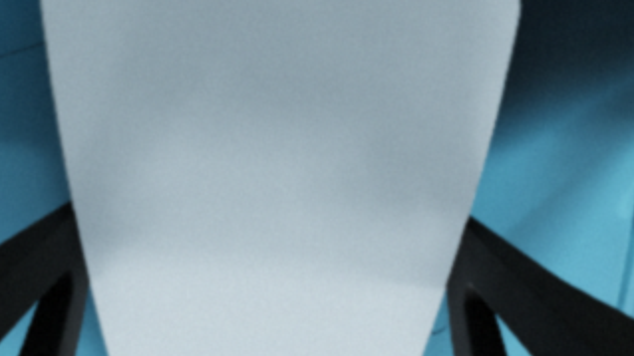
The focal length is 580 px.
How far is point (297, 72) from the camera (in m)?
0.091
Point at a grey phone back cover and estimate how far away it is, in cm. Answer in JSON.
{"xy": [245, 82], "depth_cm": 9.1}
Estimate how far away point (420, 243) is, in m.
0.109
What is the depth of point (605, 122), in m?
0.128
